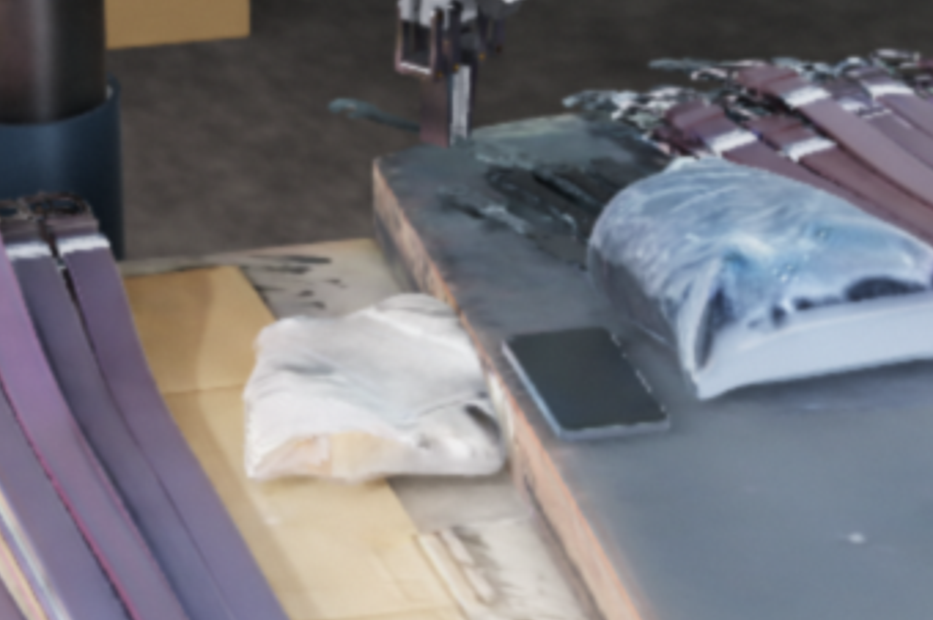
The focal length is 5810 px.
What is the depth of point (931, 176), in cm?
413.1
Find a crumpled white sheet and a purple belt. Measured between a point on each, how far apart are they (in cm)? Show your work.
Crumpled white sheet: at (429, 379), depth ~ 395.1 cm
Purple belt: at (26, 393), depth ~ 392.5 cm
Gap across the image ~ 27.4 cm
Depth gap = 395.1 - 392.5 = 2.6 cm
Total distance = sqrt(gap across the image**2 + depth gap**2) = sqrt(27.4**2 + 2.6**2) = 27.5 cm
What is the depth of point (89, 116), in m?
4.47
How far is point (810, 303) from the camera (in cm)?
386.0
